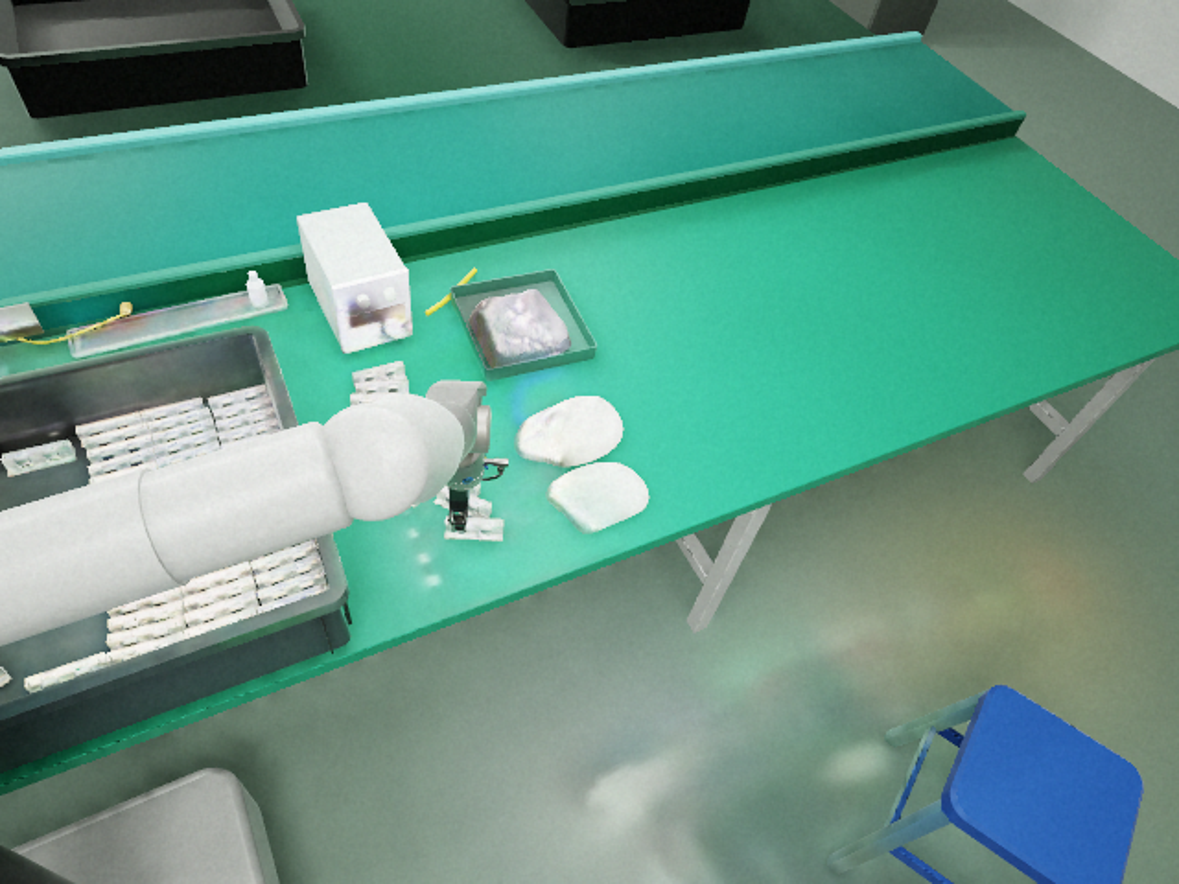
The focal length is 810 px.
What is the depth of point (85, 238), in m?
1.482
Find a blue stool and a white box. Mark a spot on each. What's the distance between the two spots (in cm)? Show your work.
Blue stool: pixel (1058, 790), depth ≈ 140.8 cm
White box: pixel (374, 284), depth ≈ 135.3 cm
Gap in the image plane ≈ 145.6 cm
Depth gap = 140.8 - 135.3 = 5.5 cm
Straight-line distance = √(gap in the image plane² + depth gap²) = √(145.6² + 5.5²) = 145.7 cm
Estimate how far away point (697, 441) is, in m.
1.419
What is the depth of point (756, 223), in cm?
183.8
